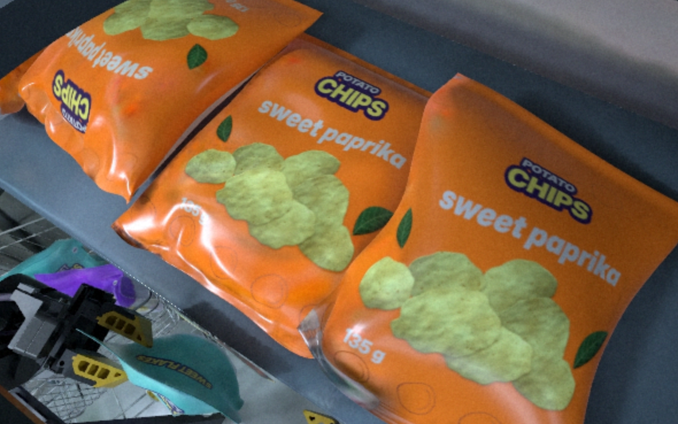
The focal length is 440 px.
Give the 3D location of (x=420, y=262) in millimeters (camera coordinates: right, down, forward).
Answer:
(54, 34, 294)

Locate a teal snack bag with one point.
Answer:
(213, 383)

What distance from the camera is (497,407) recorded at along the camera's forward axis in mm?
282

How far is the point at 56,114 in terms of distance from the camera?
43.0 cm

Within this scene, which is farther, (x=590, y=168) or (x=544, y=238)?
(x=590, y=168)

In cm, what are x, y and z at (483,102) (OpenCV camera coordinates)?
(11.7, -8.9, 35.7)

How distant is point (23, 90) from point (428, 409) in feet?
1.52

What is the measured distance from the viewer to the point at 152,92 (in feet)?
1.26

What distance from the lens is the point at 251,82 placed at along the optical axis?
42.8 centimetres

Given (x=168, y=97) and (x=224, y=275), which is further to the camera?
(x=168, y=97)

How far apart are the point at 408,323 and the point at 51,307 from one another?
14.91 inches

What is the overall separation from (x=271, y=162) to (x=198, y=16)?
159 mm

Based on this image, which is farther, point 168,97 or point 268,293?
point 168,97

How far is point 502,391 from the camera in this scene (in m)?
0.28

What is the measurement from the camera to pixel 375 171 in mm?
370

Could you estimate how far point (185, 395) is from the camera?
1.539 feet

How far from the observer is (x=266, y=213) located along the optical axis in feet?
1.20

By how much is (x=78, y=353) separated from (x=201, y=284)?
0.23 metres
